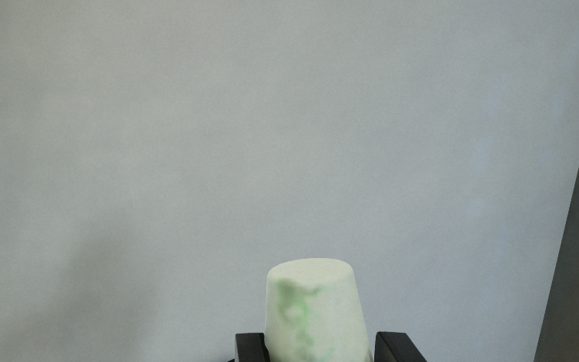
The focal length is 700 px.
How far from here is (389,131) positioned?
298mm

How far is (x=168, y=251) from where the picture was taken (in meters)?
0.23

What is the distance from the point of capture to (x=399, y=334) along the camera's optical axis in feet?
0.54

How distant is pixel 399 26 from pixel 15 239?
0.17 metres

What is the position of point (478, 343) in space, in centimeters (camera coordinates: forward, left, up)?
(42.2, -11.0, -9.5)

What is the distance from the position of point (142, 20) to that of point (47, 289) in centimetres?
8.4

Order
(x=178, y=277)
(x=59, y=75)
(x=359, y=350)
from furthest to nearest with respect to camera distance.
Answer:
(x=178, y=277)
(x=59, y=75)
(x=359, y=350)

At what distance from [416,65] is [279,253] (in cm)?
9.8

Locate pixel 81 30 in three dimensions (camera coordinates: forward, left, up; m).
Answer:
(0.187, 0.056, 0.041)

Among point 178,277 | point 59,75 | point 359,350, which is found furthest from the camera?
point 178,277

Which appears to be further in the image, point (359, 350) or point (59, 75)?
point (59, 75)

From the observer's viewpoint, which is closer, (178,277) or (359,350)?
(359,350)

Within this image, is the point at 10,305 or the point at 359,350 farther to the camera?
the point at 10,305

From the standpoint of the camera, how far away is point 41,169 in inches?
7.52

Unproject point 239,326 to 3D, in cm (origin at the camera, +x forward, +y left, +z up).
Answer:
(26.9, 2.0, -5.6)

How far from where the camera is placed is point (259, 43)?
233 mm

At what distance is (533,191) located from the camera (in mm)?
409

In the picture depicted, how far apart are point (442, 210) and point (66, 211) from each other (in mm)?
202

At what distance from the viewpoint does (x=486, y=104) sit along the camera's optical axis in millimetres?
345

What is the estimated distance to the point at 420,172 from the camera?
32.4 centimetres

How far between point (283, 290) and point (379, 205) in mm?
166

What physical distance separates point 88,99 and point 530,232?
1.007 ft

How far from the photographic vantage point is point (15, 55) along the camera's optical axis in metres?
0.18
